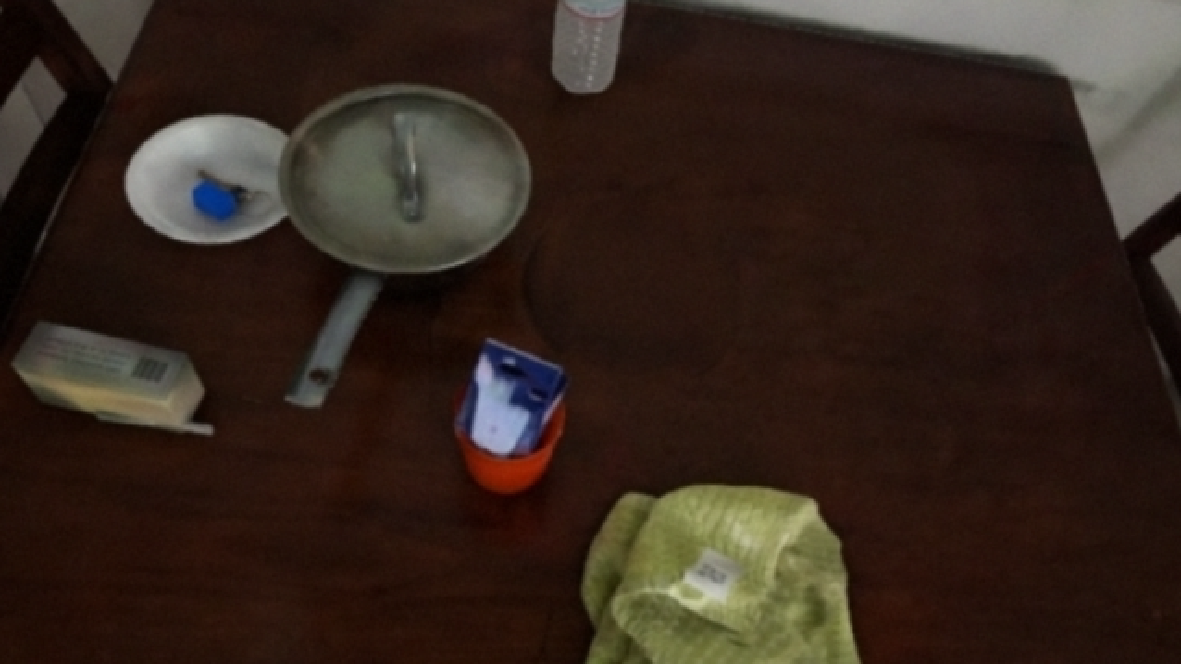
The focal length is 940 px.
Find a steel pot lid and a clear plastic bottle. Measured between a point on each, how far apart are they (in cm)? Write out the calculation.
Steel pot lid: at (376, 152), depth ≈ 74.9 cm
Clear plastic bottle: at (584, 41), depth ≈ 88.4 cm
Gap across the image ≈ 19.9 cm
Depth gap = 88.4 − 74.9 = 13.5 cm
Straight-line distance = √(gap across the image² + depth gap²) = √(19.9² + 13.5²) = 24.0 cm
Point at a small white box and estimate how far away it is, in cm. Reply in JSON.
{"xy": [117, 387], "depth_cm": 64.1}
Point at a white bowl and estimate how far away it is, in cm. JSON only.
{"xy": [180, 158], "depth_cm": 80.0}
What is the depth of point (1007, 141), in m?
1.035
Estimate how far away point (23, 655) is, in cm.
59.6
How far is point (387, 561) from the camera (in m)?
0.670
